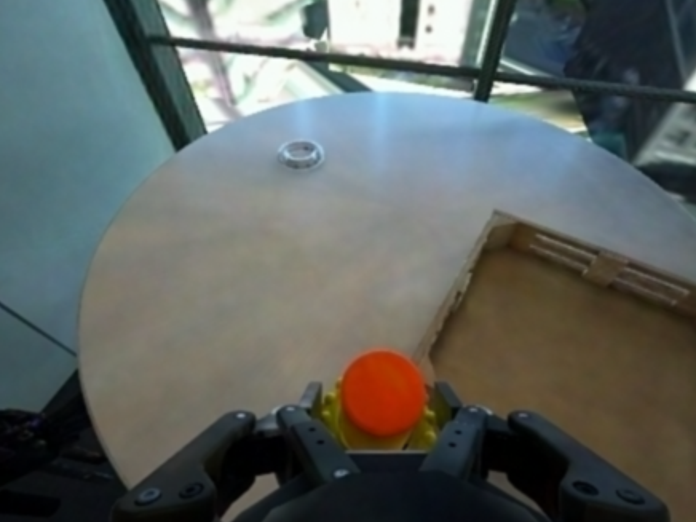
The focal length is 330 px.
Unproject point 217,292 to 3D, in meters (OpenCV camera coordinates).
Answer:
(-0.161, 0.040, 0.428)

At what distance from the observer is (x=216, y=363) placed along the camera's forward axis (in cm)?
36.7

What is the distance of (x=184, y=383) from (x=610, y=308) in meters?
0.499

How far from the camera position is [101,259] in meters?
0.470

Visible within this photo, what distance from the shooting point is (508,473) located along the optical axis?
0.125 m

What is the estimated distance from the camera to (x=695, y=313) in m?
0.368

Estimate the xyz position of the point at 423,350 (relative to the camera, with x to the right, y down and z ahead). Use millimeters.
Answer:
(73, 85, 312)

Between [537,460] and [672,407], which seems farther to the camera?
[672,407]

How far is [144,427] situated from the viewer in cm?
32.7

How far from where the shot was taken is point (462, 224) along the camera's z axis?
0.501m

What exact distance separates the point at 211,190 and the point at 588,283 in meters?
0.579

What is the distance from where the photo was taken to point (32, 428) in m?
0.426

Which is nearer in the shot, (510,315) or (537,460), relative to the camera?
(537,460)

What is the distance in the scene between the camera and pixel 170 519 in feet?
0.278

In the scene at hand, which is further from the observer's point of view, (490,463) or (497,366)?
(497,366)

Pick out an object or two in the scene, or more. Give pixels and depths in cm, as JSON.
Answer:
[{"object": "clear ring", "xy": [304, 146], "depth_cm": 62.4}, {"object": "orange stacking post", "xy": [396, 407], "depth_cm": 14.4}]

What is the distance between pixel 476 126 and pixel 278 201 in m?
0.461
